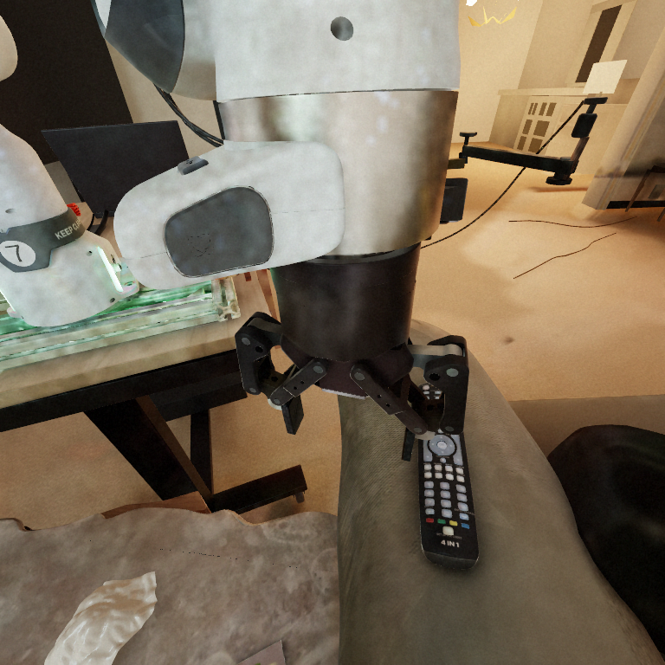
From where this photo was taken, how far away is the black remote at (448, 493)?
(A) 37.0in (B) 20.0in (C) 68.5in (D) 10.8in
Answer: (D)
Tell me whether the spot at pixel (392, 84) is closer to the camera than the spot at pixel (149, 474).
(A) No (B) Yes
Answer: (B)
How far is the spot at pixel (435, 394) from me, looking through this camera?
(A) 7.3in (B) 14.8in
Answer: (B)
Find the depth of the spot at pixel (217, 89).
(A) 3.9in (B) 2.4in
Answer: (A)
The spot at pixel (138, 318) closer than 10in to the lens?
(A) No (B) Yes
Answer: (A)
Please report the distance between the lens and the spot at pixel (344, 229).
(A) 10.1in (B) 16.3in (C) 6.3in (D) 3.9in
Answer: (D)
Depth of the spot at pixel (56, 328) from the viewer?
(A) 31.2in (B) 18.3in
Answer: (B)
